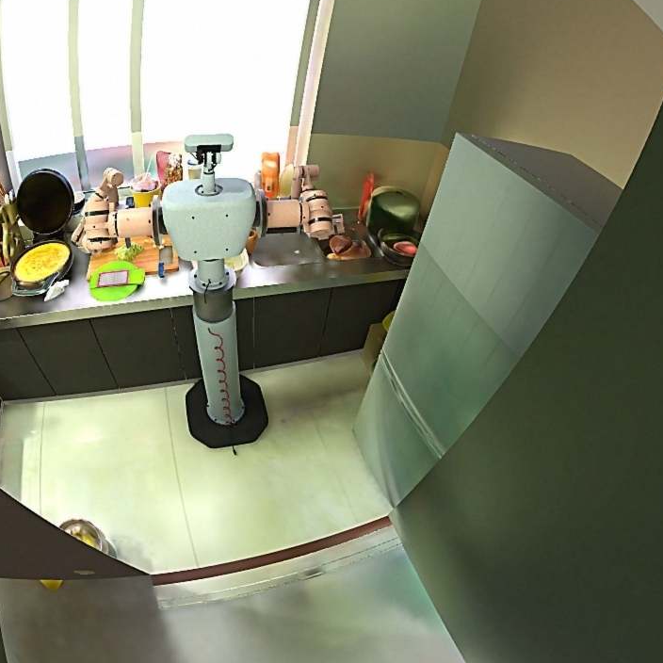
Prompt: Pixel <212, 543> or pixel <242, 394>: which one is farther away from the camera?
1: pixel <212, 543> 2: pixel <242, 394>
Response: 2

Prompt: Please identify which of pixel <370, 358> and the yellow egg crepe located at <49, 260> is nearest the camera.
1: the yellow egg crepe located at <49, 260> 2: pixel <370, 358>
Response: 1

Prompt: please estimate depth for the black electric griddle located at <54, 212>
1: 0.72m 2: 1.50m 3: 3.15m 4: 6.62m
Response: 2

